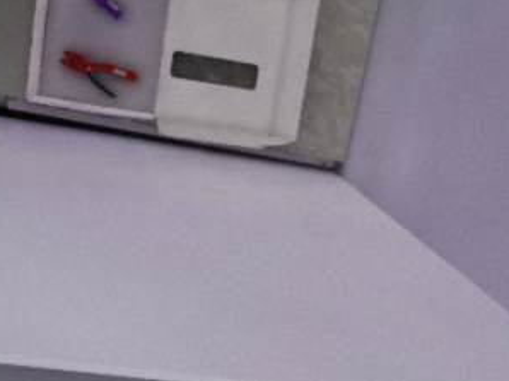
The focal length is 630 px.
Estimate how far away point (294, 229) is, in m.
0.708
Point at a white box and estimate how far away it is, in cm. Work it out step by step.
Location: (246, 69)
Endpoints: (34, 19), (309, 65)
Span in the image = √((309 - 34)² + (65 - 19)²) = 279 px
Actual span ≈ 47.6 cm
Depth = focal length × actual span / span in the image = 630 × 47.6 / 279 = 107.5 cm
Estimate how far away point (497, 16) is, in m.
0.677
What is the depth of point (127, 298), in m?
0.424
